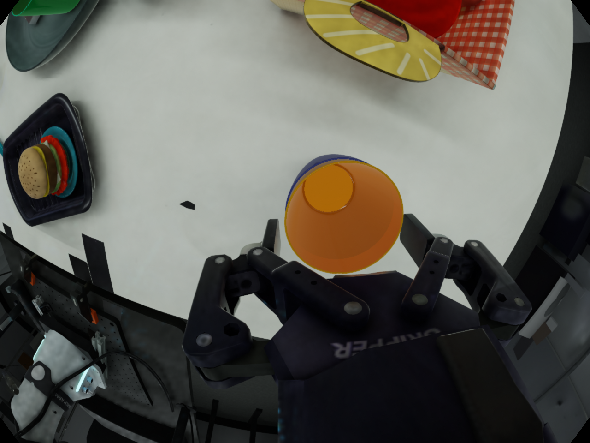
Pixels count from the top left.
Query: Find the depth of the orange cup seen at column 335, row 212. In inches, please.
Result: 9.0 inches
Query: Find the depth of the toy hamburger seen at column 38, row 175. In inches, please.
Result: 6.4 inches
Query: Find the depth of the surface at column 423, row 43. In inches, please.
Result: 3.8 inches
Query: Find the depth of the surface at column 292, row 288. In inches, please.
Result: 3.6 inches
Query: Find the depth of the surface at column 97, row 326. In inches, please.
Result: 13.5 inches
Query: Find the depth of the surface at column 62, row 231. In inches, please.
Result: 10.5 inches
Query: Can you tell how far the surface at column 330, row 320 is from the camera (inches)?
Result: 3.1 inches
Query: What's the camera's distance to the surface at column 271, row 244 (inches)?
Result: 5.1 inches
